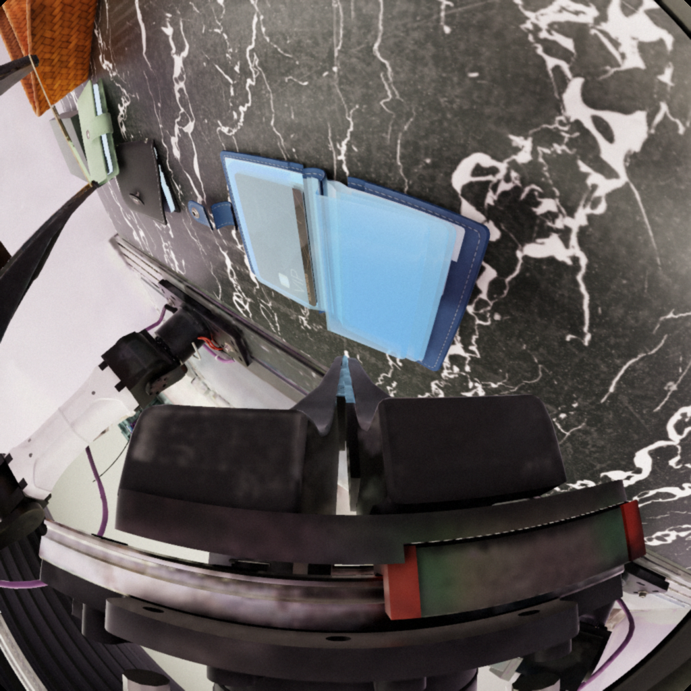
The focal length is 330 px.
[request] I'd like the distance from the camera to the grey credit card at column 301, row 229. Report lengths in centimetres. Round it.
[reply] 17 centimetres.
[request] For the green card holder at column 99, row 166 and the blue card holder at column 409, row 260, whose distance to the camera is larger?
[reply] The green card holder.
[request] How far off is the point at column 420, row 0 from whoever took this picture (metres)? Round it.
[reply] 0.06 metres.
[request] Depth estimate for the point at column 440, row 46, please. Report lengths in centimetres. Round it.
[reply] 7 centimetres.
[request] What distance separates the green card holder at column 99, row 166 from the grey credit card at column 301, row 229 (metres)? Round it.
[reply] 0.25 metres.
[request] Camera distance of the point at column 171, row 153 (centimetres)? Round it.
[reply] 21 centimetres.
